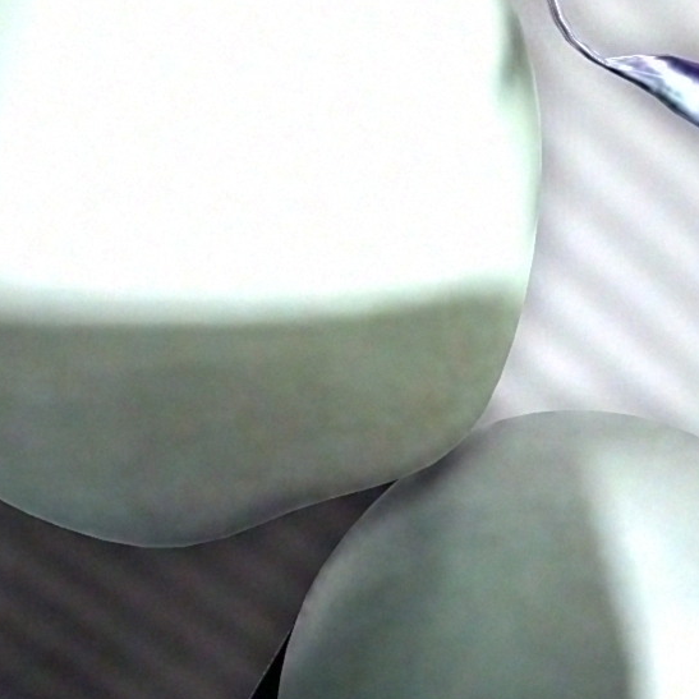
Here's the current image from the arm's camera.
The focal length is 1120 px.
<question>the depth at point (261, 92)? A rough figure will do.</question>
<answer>0.08 m</answer>
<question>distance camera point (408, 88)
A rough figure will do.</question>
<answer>0.08 m</answer>
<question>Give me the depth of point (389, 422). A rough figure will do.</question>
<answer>0.09 m</answer>
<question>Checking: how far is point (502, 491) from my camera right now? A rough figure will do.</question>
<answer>0.09 m</answer>
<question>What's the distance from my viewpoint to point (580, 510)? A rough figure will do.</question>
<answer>0.09 m</answer>
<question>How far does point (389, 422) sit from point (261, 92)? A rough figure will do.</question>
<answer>0.03 m</answer>
